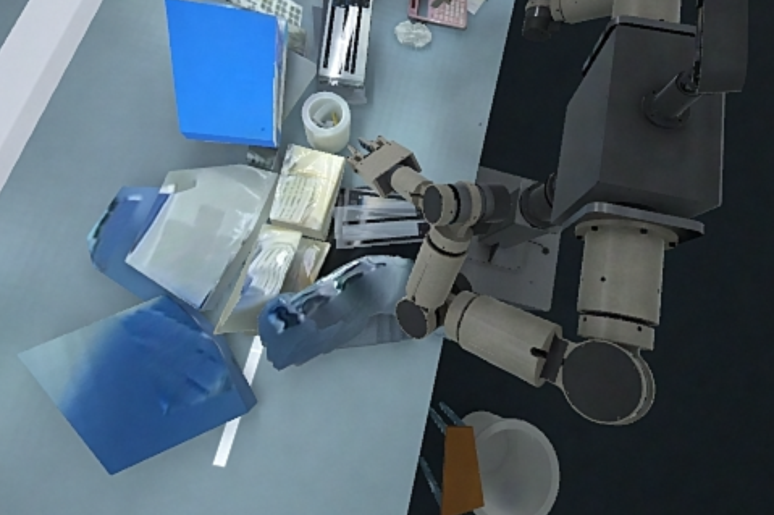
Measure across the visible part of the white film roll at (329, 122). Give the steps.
Real size ≈ 10.7 cm
Opposite edges: (303, 122), (350, 122)
Size in pixels = 350 − 303 = 47 px
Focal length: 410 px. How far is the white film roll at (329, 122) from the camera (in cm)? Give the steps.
Depth = focal length × real size ÷ size in pixels = 410 × 10.7 ÷ 47 = 93.3 cm
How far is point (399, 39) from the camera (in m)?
1.179
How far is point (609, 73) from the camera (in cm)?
67.3
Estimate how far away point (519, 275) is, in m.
1.576
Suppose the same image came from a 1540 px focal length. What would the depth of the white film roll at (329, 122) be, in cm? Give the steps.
Depth = focal length × real size ÷ size in pixels = 1540 × 10.7 ÷ 47 = 350.6 cm
